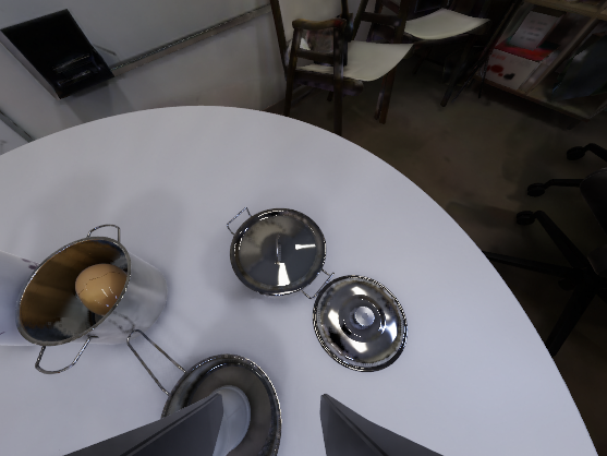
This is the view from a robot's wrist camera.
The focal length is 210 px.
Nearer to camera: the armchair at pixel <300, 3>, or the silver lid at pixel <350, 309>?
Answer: Of the armchair at pixel <300, 3> and the silver lid at pixel <350, 309>, the lower depth value goes to the silver lid.
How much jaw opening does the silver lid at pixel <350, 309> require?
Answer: From the image, the width of the silver lid at pixel <350, 309> is estimated at 95 millimetres.
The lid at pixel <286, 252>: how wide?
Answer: The true width of the lid at pixel <286, 252> is 97 millimetres.
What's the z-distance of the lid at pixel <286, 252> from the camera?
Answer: Looking through the camera, the lid at pixel <286, 252> is about 213 millimetres away.
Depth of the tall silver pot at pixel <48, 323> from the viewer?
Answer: The distance from the camera to the tall silver pot at pixel <48, 323> is 191 millimetres.
